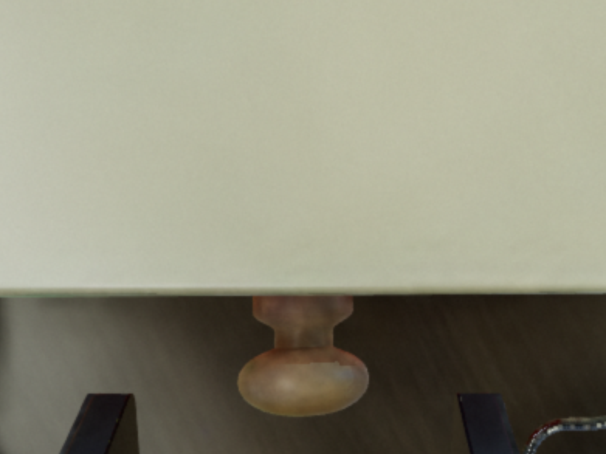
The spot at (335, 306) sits 7.2in from the camera.
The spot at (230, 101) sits 5.4in from the camera.
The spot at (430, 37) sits 5.4in from the camera.
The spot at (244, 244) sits 5.4in from the camera.
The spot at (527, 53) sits 5.3in from the camera.
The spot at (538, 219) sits 5.3in from the camera.
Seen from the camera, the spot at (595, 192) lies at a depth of 5.3in.
